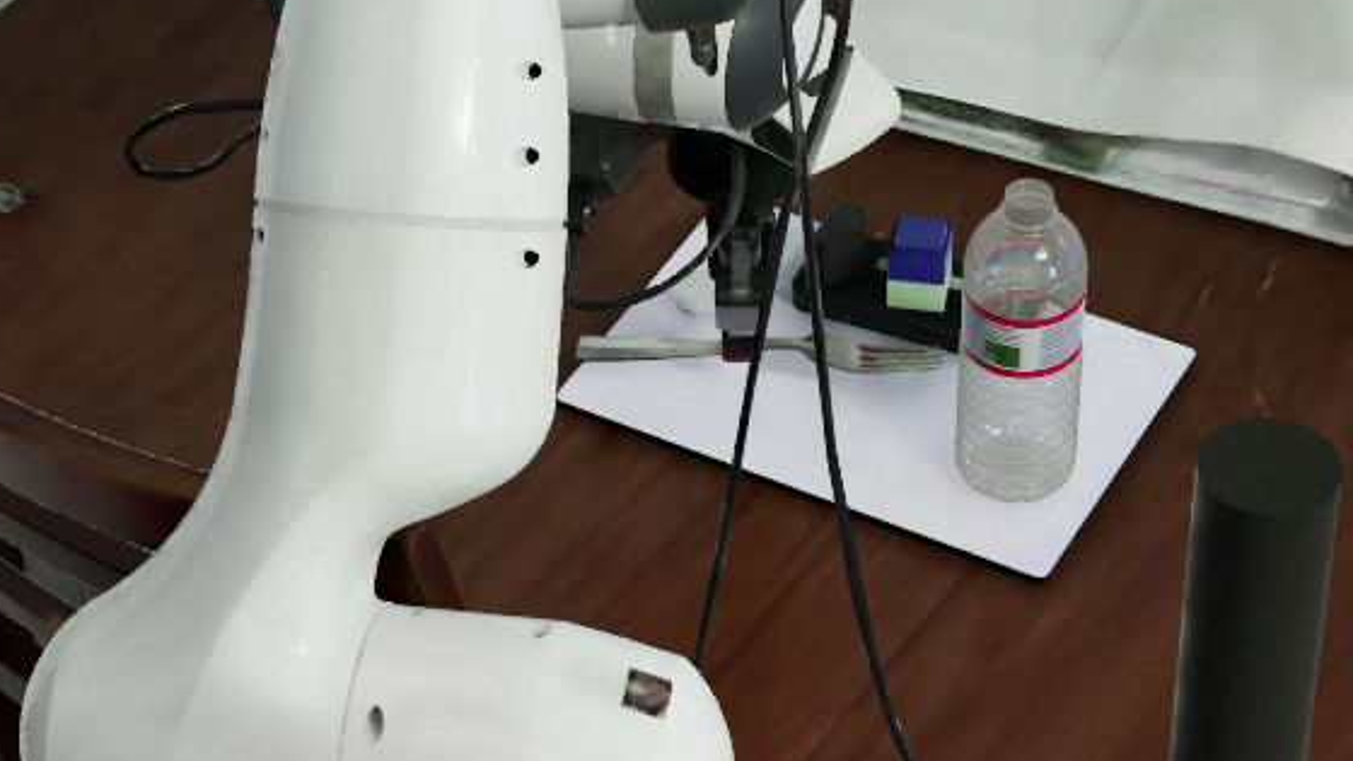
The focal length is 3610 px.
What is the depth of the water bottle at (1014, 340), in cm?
186.5
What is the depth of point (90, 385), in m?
2.04
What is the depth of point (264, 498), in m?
1.23
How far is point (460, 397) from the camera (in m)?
1.22
